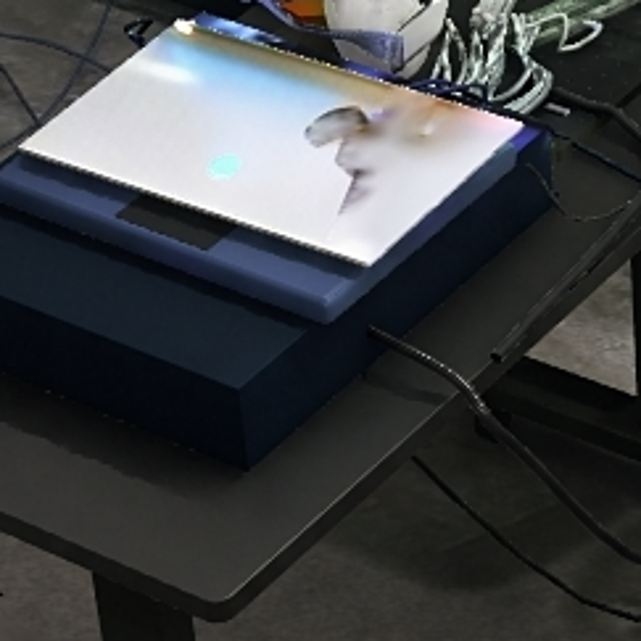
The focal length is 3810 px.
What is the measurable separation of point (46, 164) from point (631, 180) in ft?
1.858

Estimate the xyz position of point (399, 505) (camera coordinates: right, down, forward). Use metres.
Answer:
(0.093, 0.217, 4.482)

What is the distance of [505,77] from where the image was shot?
3815 millimetres

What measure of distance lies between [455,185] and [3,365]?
1.462ft

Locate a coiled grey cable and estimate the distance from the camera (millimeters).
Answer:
[481, 75], 3798 millimeters

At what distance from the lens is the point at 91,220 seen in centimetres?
348.4

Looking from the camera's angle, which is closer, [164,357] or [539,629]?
[164,357]

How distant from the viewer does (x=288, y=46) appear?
12.287 ft

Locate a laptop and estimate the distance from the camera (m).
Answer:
[257,188], 3.463 m

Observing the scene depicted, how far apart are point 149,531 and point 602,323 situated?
5.044ft

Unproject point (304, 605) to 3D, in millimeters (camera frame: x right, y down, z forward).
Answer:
(-18, 325, 4349)

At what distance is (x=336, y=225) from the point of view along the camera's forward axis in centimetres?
340.4

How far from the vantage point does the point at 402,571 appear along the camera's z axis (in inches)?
172.61

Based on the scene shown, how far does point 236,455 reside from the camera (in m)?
3.346

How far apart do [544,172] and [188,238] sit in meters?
0.380

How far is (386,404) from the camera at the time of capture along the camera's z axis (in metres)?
3.416

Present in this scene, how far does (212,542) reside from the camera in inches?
129.08

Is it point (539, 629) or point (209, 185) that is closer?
point (209, 185)
